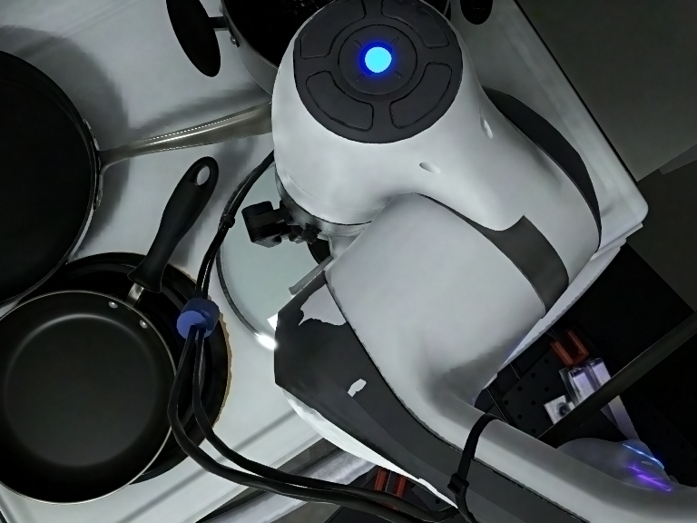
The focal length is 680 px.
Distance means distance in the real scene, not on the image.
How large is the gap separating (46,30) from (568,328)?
0.729m

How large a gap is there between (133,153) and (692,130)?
61.1 cm

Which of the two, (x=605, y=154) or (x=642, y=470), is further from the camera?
(x=605, y=154)

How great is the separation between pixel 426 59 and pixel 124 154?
1.494 ft

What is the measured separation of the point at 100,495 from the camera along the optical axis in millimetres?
646

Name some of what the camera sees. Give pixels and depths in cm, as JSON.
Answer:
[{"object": "small black frying pan", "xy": [68, 368], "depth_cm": 68.6}, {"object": "black pot", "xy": [204, 28], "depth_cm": 63.3}]

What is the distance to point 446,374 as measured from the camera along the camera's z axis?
290 millimetres

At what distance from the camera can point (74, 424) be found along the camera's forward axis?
68.1cm

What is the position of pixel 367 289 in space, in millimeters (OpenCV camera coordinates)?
(8, 12, 299)

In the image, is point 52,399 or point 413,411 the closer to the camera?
point 413,411

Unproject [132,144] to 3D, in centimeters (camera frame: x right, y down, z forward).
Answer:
(-20.7, -11.2, 64.8)

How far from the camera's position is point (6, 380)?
2.232 feet

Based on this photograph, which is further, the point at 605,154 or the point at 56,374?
the point at 605,154

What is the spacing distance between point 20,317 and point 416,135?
0.543 m

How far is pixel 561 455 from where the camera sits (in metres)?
0.250

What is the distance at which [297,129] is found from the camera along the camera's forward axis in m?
0.287

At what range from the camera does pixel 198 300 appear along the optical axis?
41.6cm

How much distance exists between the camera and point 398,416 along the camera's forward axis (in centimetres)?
27.5
